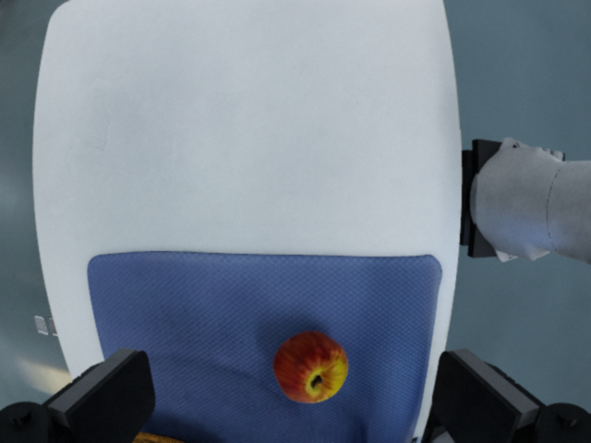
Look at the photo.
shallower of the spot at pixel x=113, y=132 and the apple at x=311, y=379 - the apple at x=311, y=379
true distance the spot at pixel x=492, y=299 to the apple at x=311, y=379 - 1.265 meters
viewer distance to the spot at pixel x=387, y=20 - 0.286 meters
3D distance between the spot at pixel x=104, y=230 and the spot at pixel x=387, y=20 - 0.412 meters
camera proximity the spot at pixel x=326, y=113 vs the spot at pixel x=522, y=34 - the spot at pixel x=326, y=113
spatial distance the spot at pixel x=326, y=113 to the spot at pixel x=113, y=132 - 0.244 meters
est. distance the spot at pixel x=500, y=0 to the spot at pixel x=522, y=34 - 0.199 meters
